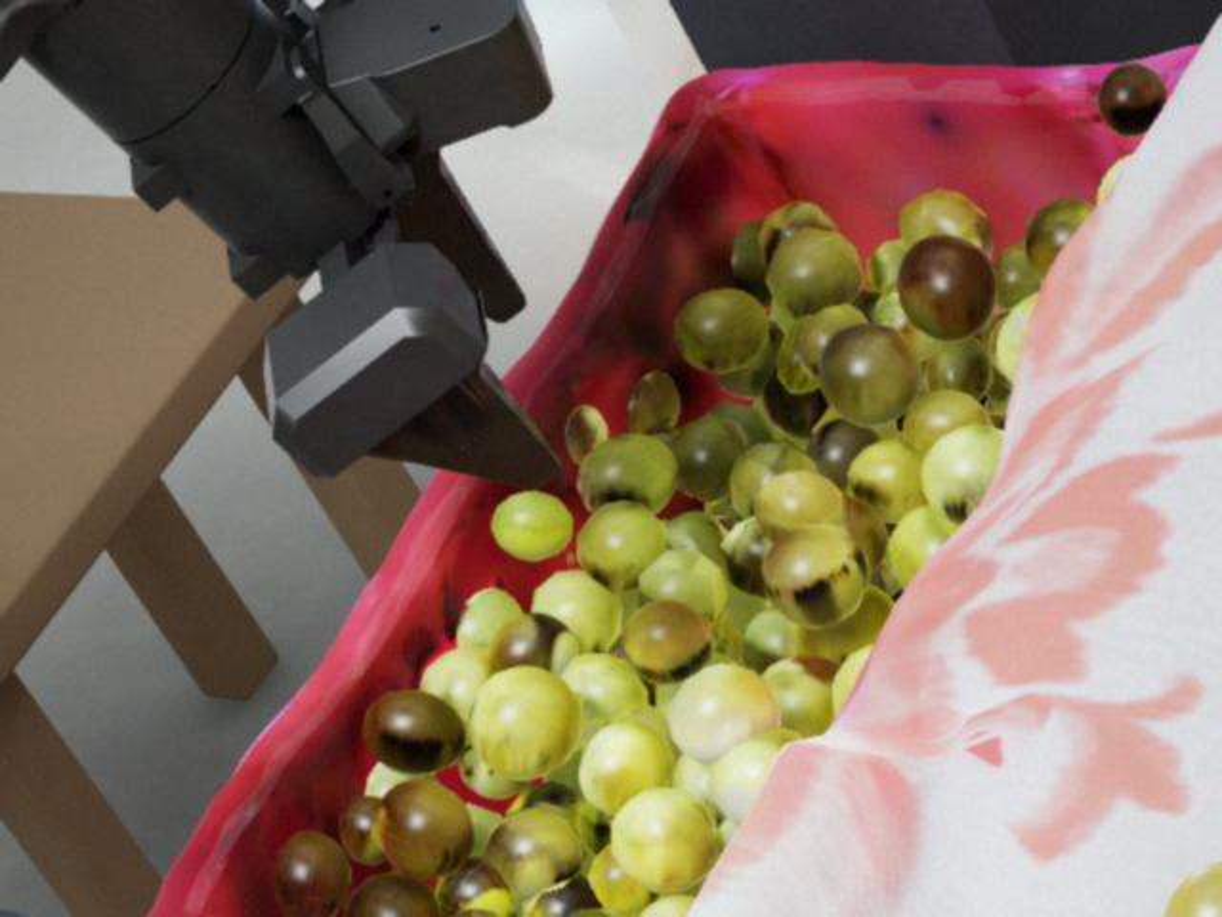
How far from the camera would you say the round fruit at column 804, row 577 is in meters?
1.47 meters
Width of the round fruit at column 804, row 577 please. [meters]
0.03 meters
